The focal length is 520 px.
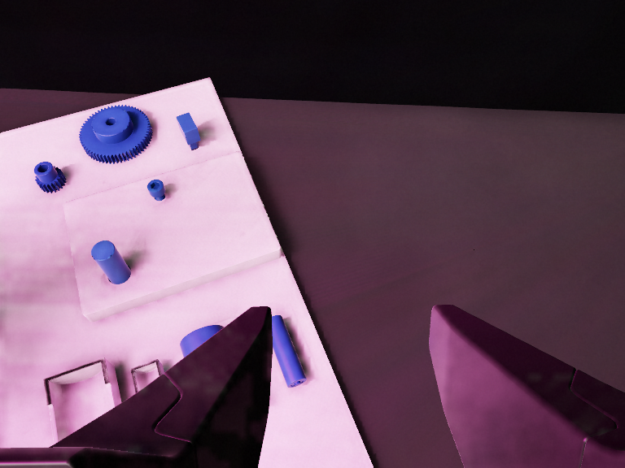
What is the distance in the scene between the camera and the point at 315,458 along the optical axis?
334mm

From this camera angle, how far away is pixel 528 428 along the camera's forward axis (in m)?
0.069

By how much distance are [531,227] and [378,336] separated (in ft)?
0.536

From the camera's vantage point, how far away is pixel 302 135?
1.592ft

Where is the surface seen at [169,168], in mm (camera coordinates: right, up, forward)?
(-125, 57, 457)

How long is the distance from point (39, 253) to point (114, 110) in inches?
5.58

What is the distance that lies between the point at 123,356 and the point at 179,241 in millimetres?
93

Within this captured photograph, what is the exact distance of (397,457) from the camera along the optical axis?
34.1 cm

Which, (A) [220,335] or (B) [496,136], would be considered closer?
(A) [220,335]

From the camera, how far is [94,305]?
37.5 centimetres

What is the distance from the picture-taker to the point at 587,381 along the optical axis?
7.0 cm

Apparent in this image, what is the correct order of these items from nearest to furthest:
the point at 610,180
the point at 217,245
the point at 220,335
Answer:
the point at 220,335 → the point at 217,245 → the point at 610,180

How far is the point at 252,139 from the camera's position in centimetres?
48.3

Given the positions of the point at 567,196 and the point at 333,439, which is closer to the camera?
the point at 333,439

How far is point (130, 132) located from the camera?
46.3 cm

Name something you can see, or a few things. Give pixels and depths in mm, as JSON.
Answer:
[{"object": "large blue disc", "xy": [118, 127], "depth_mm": 454}, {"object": "thin blue cylinder", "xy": [295, 377], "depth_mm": 347}, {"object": "small blue gear", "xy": [51, 183], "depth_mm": 436}]

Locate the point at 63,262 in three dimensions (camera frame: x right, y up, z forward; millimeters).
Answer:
(-195, -23, 408)

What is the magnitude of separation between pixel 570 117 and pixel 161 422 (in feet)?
1.725
